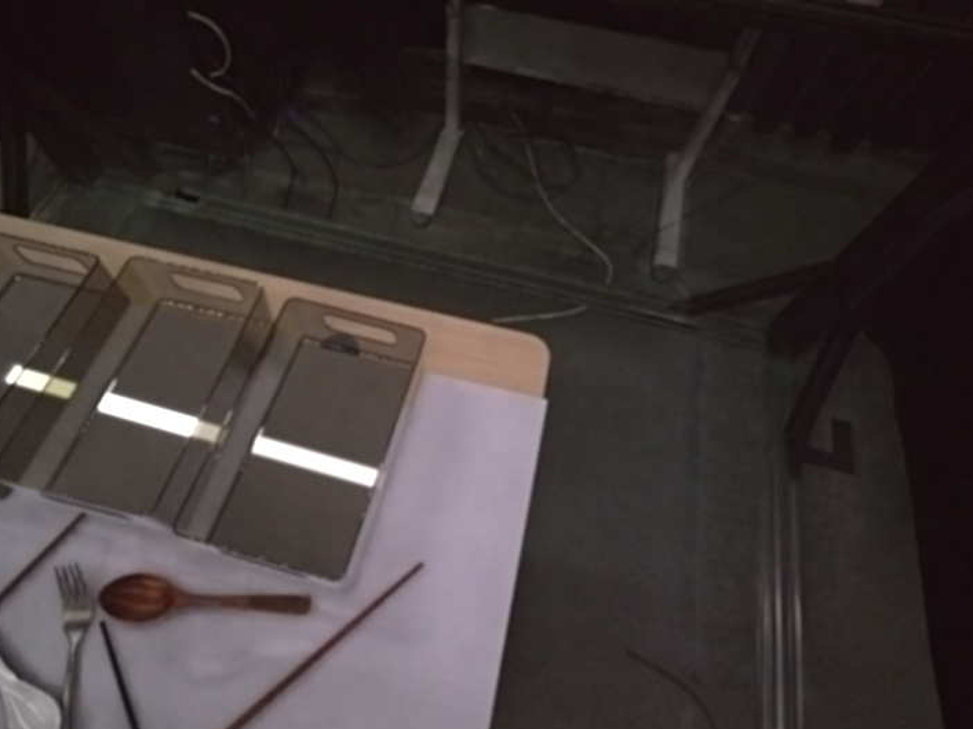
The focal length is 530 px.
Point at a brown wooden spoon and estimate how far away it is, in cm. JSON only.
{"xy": [150, 596], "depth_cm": 49.0}
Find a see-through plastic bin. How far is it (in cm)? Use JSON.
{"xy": [331, 463], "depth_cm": 55.5}
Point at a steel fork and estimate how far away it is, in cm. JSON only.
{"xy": [73, 629], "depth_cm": 47.5}
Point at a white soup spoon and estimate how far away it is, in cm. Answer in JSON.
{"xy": [39, 725], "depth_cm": 44.1}
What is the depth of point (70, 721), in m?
0.44
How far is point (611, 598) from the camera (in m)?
1.11
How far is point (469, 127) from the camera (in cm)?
173.1
